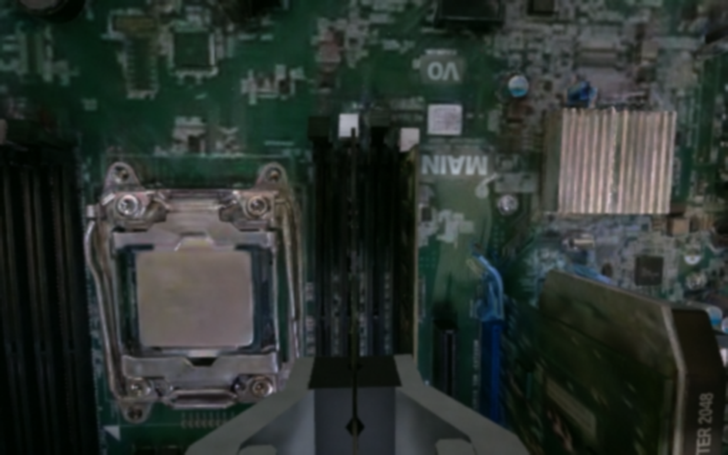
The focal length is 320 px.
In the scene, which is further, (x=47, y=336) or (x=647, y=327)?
(x=47, y=336)

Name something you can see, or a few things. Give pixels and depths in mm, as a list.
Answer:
- silver processor (202, 290): 120 mm
- green ram module (410, 333): 103 mm

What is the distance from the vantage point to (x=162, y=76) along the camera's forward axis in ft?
0.396

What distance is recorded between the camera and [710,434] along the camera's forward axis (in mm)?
63

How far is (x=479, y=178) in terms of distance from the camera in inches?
5.05

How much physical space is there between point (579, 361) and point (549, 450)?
0.033 metres

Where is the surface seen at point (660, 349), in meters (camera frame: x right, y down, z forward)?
(0.061, 0.025, 0.065)

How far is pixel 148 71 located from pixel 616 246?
0.650 feet

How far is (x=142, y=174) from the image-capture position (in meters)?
0.123

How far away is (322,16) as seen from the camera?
0.398 feet

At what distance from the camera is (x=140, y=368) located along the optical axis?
0.121 meters

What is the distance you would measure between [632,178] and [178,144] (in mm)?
174

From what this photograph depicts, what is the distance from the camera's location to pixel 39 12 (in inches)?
4.39

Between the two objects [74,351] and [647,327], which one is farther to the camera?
[74,351]

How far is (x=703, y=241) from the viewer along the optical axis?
13.5cm

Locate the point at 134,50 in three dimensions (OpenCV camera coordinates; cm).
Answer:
(-8.6, -6.6, 11.9)

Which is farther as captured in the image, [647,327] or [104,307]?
[104,307]

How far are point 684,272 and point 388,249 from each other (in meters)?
0.126
